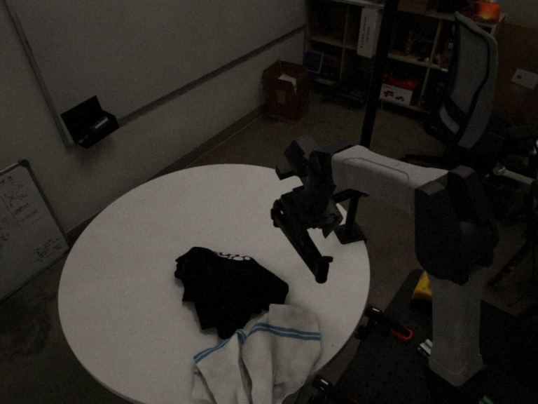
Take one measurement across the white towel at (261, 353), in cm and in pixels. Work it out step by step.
True size: about 28.9 cm
Edges: (197, 353), (320, 353)
Apparent size = 320 - 197 = 123 px
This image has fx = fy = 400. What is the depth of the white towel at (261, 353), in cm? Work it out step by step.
Depth = focal length * true size / apparent size = 400 * 28.9 / 123 = 94.0 cm
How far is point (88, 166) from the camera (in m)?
2.076
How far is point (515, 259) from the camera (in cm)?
176.5
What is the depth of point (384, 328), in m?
0.877
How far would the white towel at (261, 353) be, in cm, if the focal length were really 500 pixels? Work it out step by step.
Depth = focal length * true size / apparent size = 500 * 28.9 / 123 = 117.5 cm
